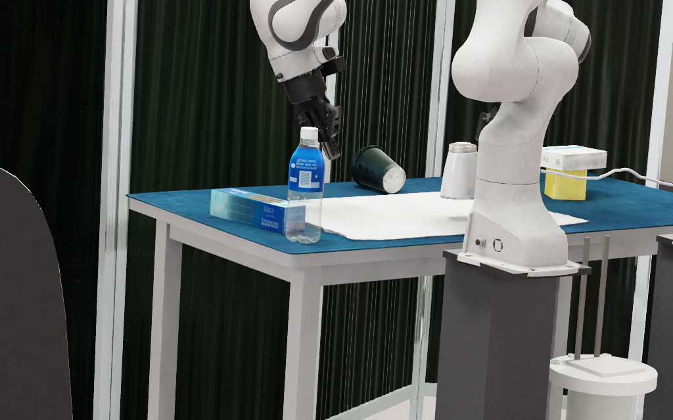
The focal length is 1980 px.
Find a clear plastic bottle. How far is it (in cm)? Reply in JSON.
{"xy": [308, 163], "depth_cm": 347.9}
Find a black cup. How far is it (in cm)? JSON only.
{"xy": [373, 175], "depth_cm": 409.1}
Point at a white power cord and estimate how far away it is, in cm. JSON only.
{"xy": [572, 177], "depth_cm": 396.0}
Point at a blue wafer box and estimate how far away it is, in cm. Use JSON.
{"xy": [264, 208], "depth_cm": 361.4}
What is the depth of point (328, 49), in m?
3.77
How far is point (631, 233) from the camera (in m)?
3.88
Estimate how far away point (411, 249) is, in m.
3.58
